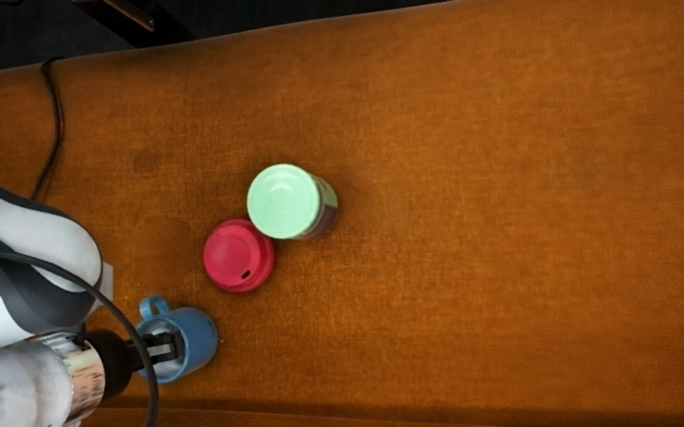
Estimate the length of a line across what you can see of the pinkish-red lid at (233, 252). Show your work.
True size ~ 9.3 cm
Endpoints: (210, 233), (265, 279)
Apparent size = sqrt((265 - 210)**2 + (279 - 233)**2) = 72 px
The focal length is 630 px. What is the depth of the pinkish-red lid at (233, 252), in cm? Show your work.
Depth = focal length * true size / apparent size = 630 * 9.3 / 72 = 81.4 cm
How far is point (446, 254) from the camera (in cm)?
76.9
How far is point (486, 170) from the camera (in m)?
0.765
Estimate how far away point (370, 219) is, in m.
0.798
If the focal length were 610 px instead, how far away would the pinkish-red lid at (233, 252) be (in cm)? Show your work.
Depth = focal length * true size / apparent size = 610 * 9.3 / 72 = 78.8 cm
